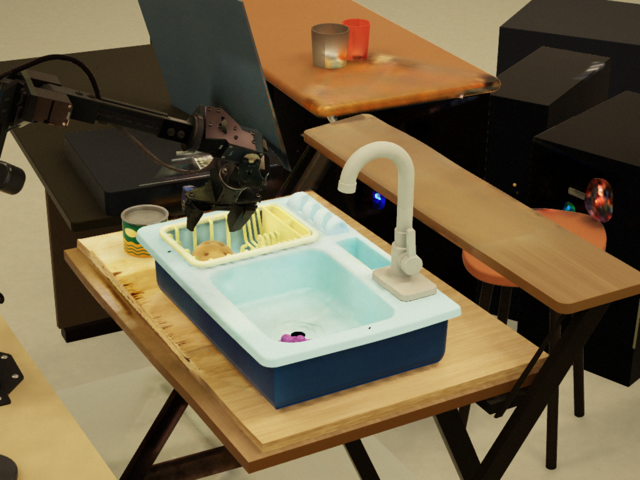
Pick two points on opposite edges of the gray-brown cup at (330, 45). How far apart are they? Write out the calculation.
Actual size ≈ 7.4 cm
Edge pixels: (312, 45), (348, 45)
Apparent size = 348 - 312 = 36 px
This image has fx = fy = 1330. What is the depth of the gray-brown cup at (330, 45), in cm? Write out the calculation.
Distance = focal length · actual size / apparent size = 1330 · 7.4 / 36 = 273.4 cm
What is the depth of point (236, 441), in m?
1.47
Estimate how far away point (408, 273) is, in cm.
158.9
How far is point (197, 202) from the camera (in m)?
1.69
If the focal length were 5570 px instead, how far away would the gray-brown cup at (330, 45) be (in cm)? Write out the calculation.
Distance = focal length · actual size / apparent size = 5570 · 7.4 / 36 = 1144.9 cm
